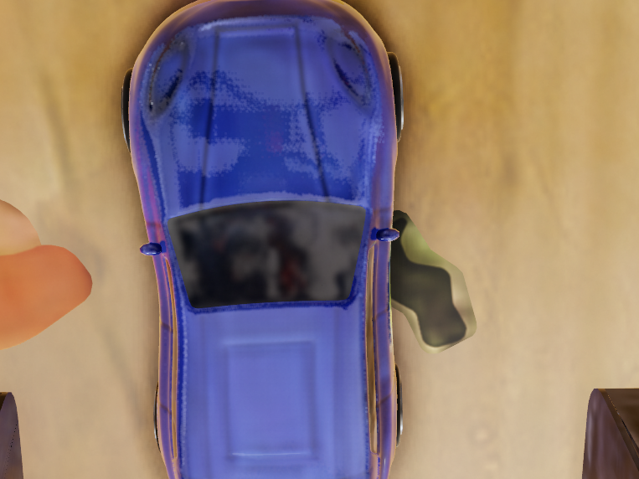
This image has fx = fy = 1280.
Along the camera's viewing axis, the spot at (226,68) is 15 centimetres out.
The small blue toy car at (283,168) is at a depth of 15 centimetres.
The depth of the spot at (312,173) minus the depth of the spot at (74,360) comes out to -3 centimetres.
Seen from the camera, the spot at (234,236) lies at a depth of 15 centimetres.
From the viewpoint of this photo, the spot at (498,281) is 17 centimetres away.
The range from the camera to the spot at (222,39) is 15 centimetres.
